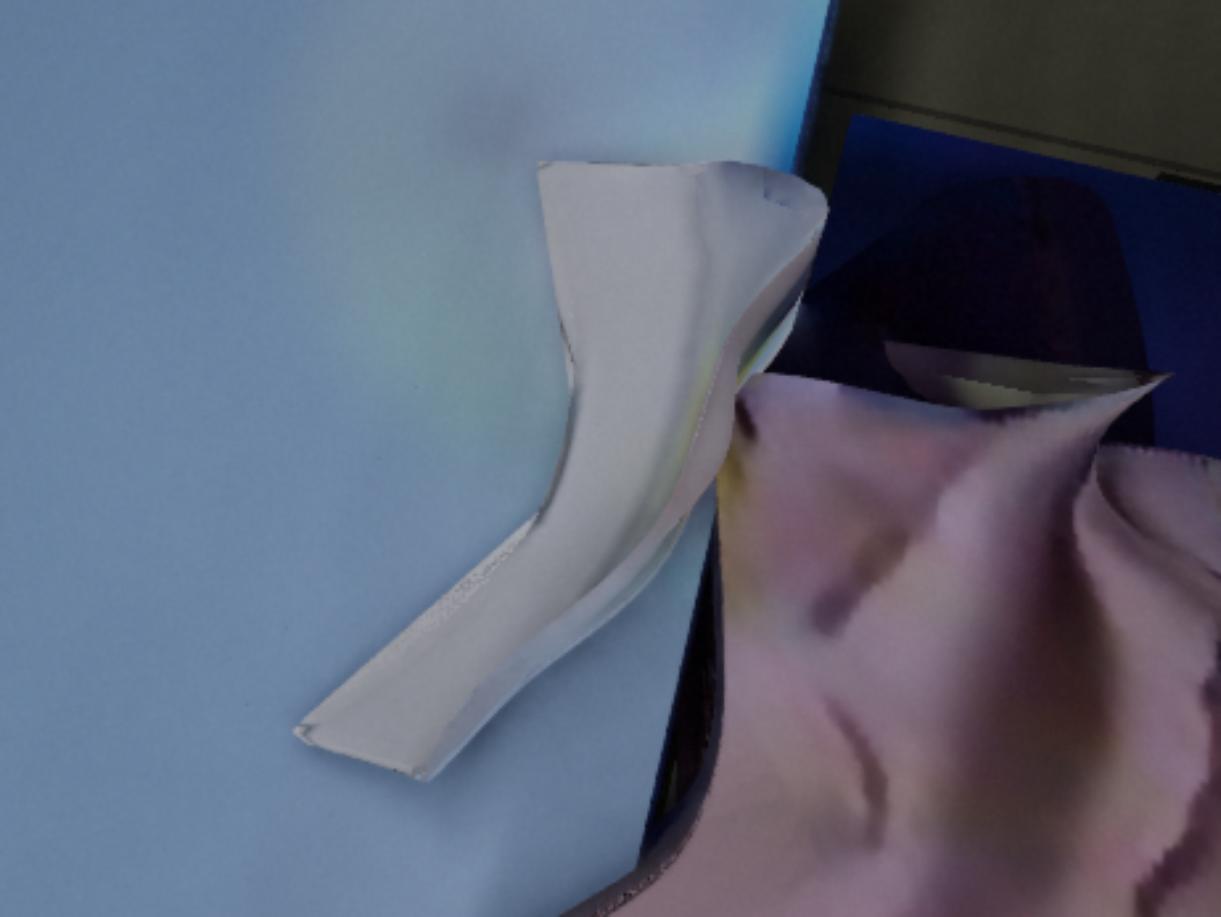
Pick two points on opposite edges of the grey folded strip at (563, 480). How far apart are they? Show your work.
Actual size ~ 22.6 cm
Edge pixels: (437, 774), (702, 161)
Size in pixels = sqrt((702 - 437)**2 + (774 - 161)**2) = 668 px
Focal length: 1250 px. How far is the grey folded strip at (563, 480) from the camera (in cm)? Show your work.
Distance from the camera = focal length * actual size / size in pixels = 1250 * 22.6 / 668 = 42.3 cm
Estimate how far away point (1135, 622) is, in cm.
42.4
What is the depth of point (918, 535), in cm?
42.2
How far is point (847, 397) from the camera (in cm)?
44.4
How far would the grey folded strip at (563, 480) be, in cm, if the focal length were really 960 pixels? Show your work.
Distance from the camera = focal length * actual size / size in pixels = 960 * 22.6 / 668 = 32.5 cm
